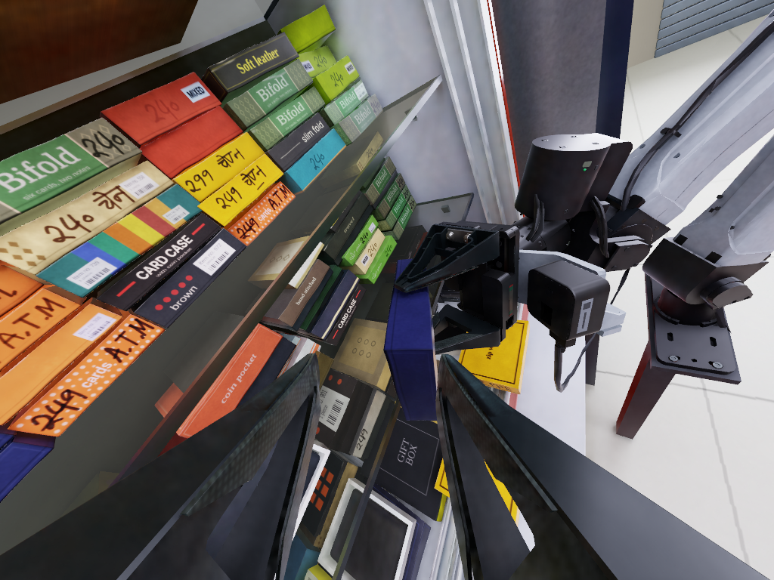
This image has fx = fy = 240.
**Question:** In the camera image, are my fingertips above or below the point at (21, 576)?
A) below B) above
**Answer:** B

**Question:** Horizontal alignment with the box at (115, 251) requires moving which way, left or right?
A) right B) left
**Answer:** B

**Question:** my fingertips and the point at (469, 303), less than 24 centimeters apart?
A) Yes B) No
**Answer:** A

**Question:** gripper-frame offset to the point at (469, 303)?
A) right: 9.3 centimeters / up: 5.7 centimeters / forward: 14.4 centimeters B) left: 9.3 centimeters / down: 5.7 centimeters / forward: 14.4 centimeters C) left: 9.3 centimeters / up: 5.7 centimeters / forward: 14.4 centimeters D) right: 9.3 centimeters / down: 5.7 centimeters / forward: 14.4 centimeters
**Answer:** D

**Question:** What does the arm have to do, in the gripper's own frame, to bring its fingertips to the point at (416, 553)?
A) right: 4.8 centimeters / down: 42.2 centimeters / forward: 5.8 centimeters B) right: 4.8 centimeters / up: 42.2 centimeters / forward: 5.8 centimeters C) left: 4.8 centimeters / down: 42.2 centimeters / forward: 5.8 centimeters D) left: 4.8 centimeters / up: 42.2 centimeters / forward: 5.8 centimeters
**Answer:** A

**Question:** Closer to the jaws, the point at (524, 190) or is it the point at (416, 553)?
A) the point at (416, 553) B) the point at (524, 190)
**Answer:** B

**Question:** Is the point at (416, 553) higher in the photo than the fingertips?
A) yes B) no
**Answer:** B

